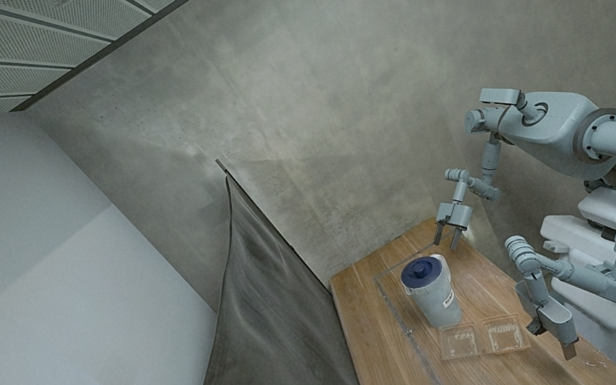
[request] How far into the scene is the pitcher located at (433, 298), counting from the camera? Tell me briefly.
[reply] 1.17 m or so.
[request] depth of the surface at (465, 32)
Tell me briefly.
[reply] I'd estimate 1.62 m.
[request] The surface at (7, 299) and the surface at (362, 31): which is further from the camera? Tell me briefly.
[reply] The more distant is the surface at (362, 31).
